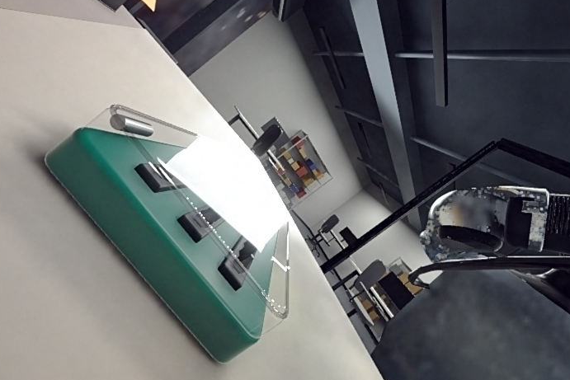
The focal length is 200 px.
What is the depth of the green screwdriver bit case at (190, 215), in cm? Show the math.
Real span ≈ 9.0 cm
Edge pixels: (101, 113), (282, 321)
Span in pixels = sqrt((282 - 101)^2 + (321 - 113)^2) = 276 px
Distance = focal length * real span / span in pixels = 200 * 9.0 / 276 = 6.5 cm
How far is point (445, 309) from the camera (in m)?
0.333
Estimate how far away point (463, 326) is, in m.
0.307
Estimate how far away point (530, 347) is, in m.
0.262
